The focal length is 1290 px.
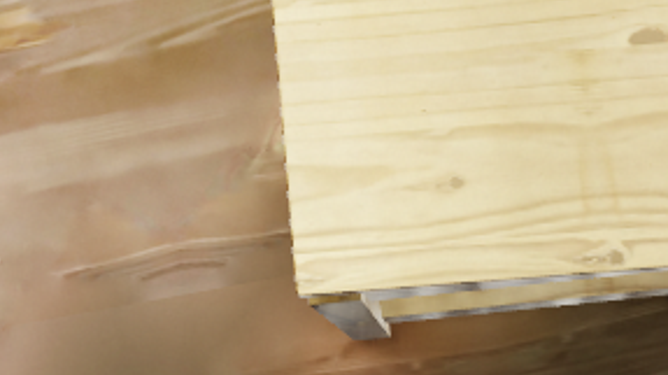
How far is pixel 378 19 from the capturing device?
3.197 feet

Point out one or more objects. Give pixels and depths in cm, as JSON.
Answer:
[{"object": "stool", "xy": [531, 143], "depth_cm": 94.7}]

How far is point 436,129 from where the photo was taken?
956 mm

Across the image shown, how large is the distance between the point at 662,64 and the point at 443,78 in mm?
163

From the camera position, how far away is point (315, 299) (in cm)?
96.2

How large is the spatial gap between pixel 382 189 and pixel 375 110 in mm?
60

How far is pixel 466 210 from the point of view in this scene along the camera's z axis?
3.093ft

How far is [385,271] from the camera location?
94.1cm

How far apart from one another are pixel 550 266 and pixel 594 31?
0.180m

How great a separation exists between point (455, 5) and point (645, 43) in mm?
145

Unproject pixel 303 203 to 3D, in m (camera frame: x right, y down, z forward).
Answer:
(-0.022, 0.012, 0.955)

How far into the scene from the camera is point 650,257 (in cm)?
92.4

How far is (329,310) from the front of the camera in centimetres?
101.8

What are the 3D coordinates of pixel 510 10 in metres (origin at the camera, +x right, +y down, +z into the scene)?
(0.133, -0.133, 0.966)

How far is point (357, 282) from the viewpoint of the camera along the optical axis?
0.941 meters
